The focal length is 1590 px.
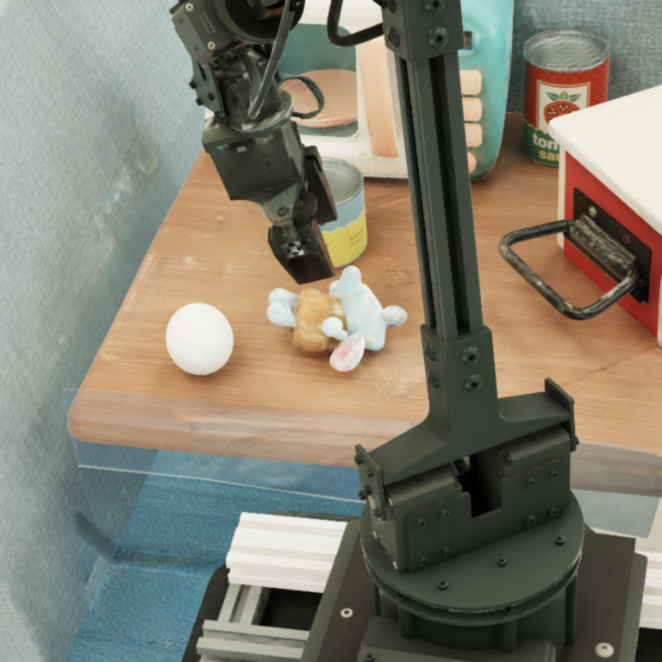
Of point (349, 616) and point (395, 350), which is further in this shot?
point (395, 350)

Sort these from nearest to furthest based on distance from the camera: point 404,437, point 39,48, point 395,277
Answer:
point 404,437, point 395,277, point 39,48

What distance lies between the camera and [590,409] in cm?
96.8

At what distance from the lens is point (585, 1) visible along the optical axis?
118.3 centimetres

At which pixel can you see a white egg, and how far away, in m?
(197,344), 0.989 m

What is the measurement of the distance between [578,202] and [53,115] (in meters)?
0.394

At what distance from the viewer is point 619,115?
1041 mm

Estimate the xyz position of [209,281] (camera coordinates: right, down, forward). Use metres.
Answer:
(-0.083, -0.034, 1.097)

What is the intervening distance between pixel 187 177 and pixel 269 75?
0.440 m

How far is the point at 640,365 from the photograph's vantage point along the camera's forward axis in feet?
3.271

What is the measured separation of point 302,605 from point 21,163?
398 millimetres

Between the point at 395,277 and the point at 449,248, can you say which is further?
the point at 395,277

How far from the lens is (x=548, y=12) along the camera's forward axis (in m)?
1.195

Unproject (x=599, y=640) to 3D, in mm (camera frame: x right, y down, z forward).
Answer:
(132, 152, 784)

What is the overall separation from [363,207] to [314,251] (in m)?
0.161

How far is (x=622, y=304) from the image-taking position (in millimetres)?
1040

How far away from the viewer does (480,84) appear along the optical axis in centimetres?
110.6

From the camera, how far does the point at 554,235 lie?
1.113 meters
